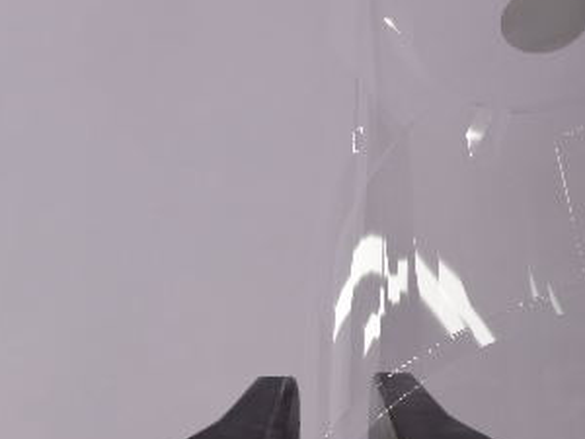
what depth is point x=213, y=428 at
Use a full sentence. Point x=213, y=428 is at a depth of 12.9 cm.
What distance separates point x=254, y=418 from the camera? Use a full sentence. The distance between the lens and point x=254, y=418 is 13.3 cm.
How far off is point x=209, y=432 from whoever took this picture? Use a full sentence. The camera sees point x=209, y=432 at a depth of 12.8 cm.
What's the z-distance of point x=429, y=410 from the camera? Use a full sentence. Seen from the camera, point x=429, y=410 lies at a depth of 13.5 cm.
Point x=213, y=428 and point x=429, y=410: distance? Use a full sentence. The straight-line distance between point x=213, y=428 and point x=429, y=410 is 2.3 cm.
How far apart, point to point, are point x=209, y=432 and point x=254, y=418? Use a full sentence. The estimated distance from point x=254, y=418 to point x=209, y=432 is 0.7 cm.
